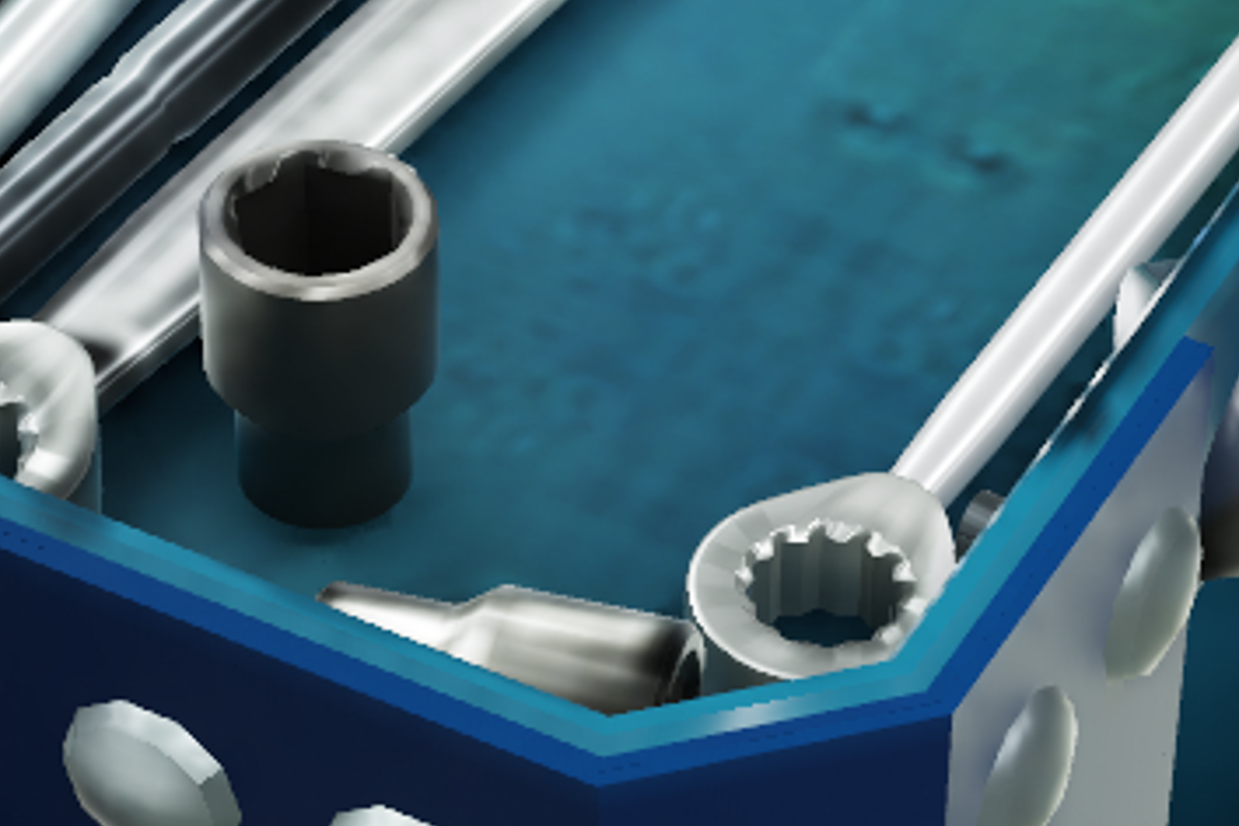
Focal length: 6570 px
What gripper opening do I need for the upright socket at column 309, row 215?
1.6 centimetres
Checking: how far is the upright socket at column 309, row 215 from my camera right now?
46.0 centimetres
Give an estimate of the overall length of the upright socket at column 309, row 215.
2.8 centimetres
